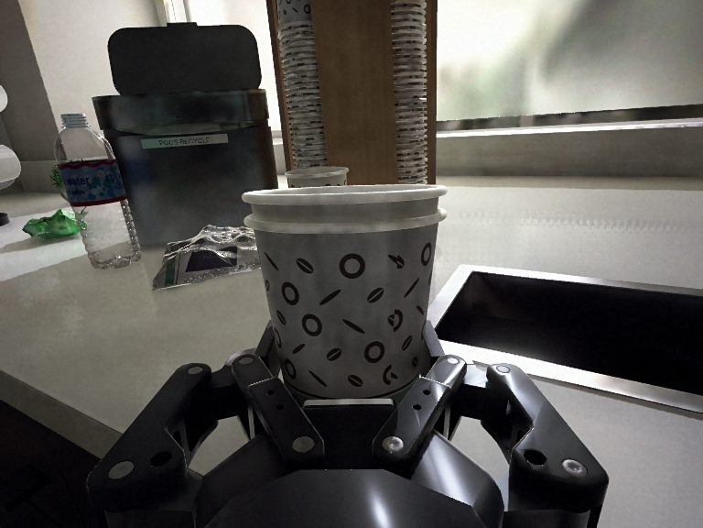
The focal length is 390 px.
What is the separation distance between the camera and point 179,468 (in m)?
0.110

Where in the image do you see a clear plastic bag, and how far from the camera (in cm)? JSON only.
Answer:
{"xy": [232, 245], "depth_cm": 51.1}

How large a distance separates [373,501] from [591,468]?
0.238 ft

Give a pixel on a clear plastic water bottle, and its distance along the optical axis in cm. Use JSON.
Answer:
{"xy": [85, 180], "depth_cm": 47.2}

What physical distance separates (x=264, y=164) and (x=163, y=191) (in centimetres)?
15.6

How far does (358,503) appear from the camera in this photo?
71mm

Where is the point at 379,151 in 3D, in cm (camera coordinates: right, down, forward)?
(3.7, -14.7, 51.3)

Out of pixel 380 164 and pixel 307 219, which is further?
pixel 380 164

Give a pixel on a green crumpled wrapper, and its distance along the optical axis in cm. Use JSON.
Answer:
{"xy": [43, 230], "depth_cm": 67.9}

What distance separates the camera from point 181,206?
0.600 metres

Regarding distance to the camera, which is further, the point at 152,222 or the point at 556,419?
the point at 152,222

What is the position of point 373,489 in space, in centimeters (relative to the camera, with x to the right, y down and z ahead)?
(0.4, 4.2, 7.3)

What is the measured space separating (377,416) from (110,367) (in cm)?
26.3

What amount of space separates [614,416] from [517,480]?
15.2 cm

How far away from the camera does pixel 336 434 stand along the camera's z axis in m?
0.121

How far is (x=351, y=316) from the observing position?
148 millimetres

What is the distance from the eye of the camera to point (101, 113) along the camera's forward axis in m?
0.544

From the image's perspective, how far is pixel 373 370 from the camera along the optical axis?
157 mm

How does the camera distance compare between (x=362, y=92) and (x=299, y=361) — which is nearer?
(x=299, y=361)

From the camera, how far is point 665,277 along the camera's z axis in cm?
38.8
